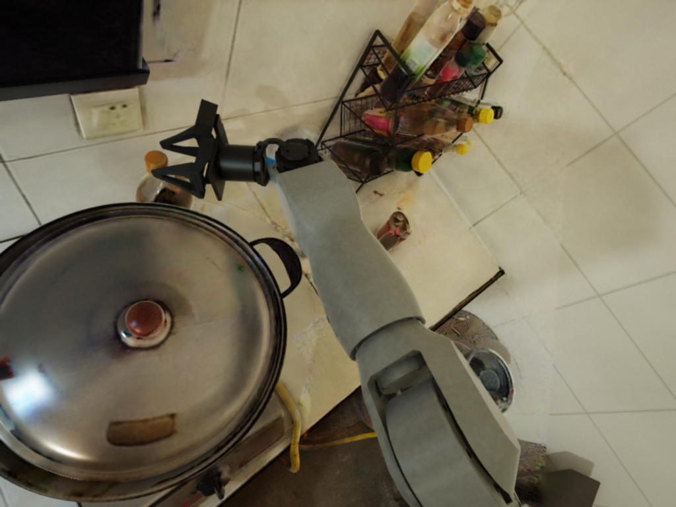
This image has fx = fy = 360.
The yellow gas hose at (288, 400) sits 699 millimeters from the camera.
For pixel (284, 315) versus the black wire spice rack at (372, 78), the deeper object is the black wire spice rack at (372, 78).
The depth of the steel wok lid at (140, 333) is 401 millimeters.
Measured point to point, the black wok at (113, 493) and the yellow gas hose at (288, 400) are 351 millimeters apart.
